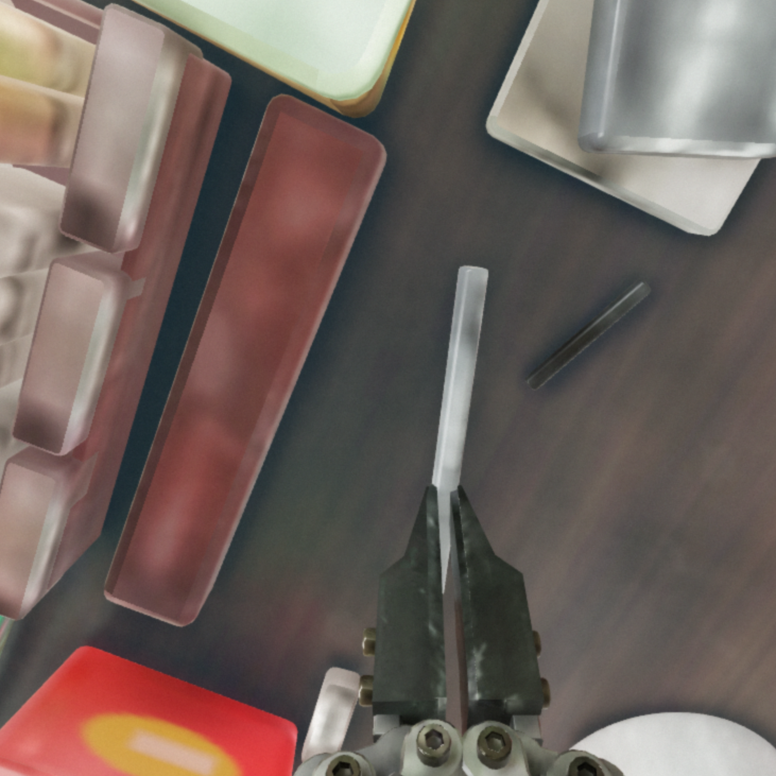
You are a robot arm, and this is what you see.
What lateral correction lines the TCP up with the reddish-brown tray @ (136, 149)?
Left 2.5 inches.
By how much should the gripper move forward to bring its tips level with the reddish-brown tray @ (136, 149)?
0.5 inches.
